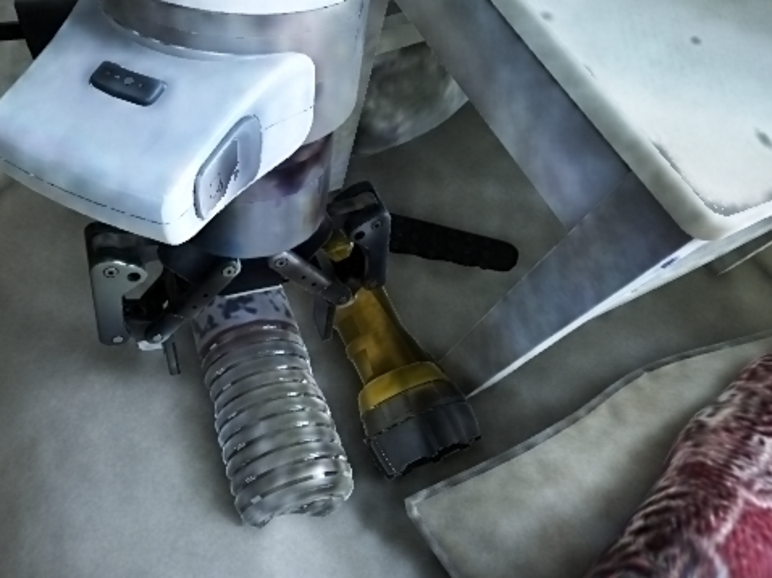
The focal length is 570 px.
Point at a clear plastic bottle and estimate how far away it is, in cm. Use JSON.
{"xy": [296, 425], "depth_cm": 31.2}
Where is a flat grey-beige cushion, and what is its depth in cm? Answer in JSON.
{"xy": [528, 535], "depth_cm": 30.4}
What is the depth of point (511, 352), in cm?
32.4
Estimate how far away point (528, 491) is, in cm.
31.9
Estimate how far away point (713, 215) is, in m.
0.183
